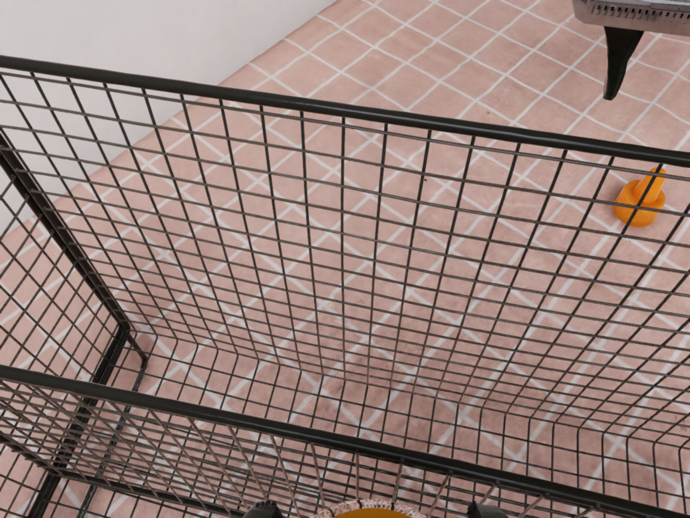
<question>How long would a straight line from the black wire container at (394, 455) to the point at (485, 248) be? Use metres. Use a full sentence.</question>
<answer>The point at (485, 248) lies at a distance from the black wire container at (394, 455) of about 0.079 metres.</answer>
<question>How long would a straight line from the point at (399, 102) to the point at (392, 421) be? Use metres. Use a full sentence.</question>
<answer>The point at (392, 421) lies at a distance from the point at (399, 102) of about 0.285 metres.</answer>
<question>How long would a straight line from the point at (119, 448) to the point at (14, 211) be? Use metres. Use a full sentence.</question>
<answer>The point at (14, 211) lies at a distance from the point at (119, 448) of about 0.288 metres.</answer>
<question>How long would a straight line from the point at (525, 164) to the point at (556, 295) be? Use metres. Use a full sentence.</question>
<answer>The point at (556, 295) lies at a distance from the point at (525, 164) of about 0.288 metres.</answer>
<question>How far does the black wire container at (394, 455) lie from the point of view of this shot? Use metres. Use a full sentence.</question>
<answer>The black wire container at (394, 455) lies at roughly 0.160 metres from the camera.</answer>
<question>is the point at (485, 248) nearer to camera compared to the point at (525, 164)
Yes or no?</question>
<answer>Yes.</answer>
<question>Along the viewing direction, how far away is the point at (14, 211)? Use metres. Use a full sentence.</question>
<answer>Seen from the camera, the point at (14, 211) lies at a depth of 0.446 metres.</answer>
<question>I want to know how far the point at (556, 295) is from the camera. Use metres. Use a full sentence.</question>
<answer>From the lens, the point at (556, 295) is about 0.216 metres away.</answer>
